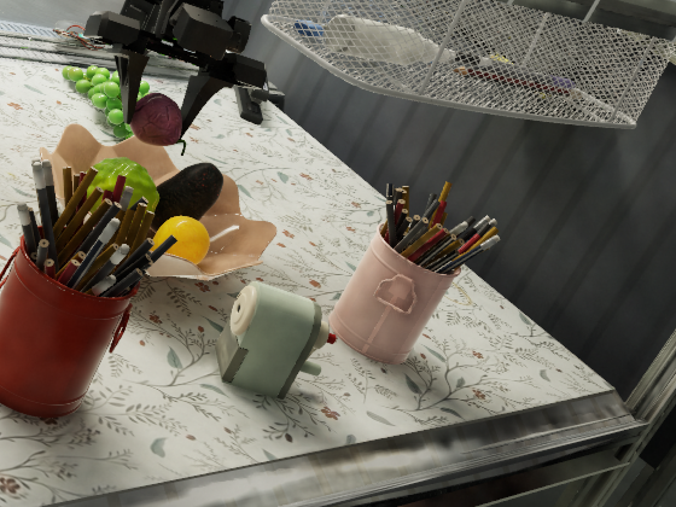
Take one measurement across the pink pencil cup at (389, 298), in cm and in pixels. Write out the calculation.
Actual size ≈ 8.9 cm
Endpoints: (352, 276), (428, 321)
Size in the image = sqrt((428 - 352)^2 + (321 - 276)^2) = 88 px
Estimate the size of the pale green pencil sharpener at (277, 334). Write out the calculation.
Actual size ≈ 9.6 cm
Endpoints: (258, 393), (291, 293)
Size in the image = sqrt((291 - 258)^2 + (393 - 293)^2) = 105 px
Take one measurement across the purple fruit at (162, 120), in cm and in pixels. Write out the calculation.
Actual size ≈ 5.2 cm
Endpoints: (154, 145), (170, 97)
Size in the image = sqrt((170 - 154)^2 + (145 - 97)^2) = 51 px
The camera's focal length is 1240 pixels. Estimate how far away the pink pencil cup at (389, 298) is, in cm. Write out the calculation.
Distance = focal length * actual size / size in the image = 1240 * 8.9 / 88 = 125.4 cm
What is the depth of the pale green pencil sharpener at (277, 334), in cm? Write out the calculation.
Distance = focal length * actual size / size in the image = 1240 * 9.6 / 105 = 113.4 cm
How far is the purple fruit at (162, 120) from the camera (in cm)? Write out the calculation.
Distance = focal length * actual size / size in the image = 1240 * 5.2 / 51 = 126.4 cm
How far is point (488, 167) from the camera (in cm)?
166.4
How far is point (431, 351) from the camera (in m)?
1.341
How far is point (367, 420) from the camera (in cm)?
115.1
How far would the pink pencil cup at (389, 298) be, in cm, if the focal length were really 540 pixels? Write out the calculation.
Distance = focal length * actual size / size in the image = 540 * 8.9 / 88 = 54.6 cm
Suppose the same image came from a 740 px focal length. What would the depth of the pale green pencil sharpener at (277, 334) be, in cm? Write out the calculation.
Distance = focal length * actual size / size in the image = 740 * 9.6 / 105 = 67.7 cm
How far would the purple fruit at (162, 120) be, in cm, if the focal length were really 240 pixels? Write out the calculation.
Distance = focal length * actual size / size in the image = 240 * 5.2 / 51 = 24.5 cm
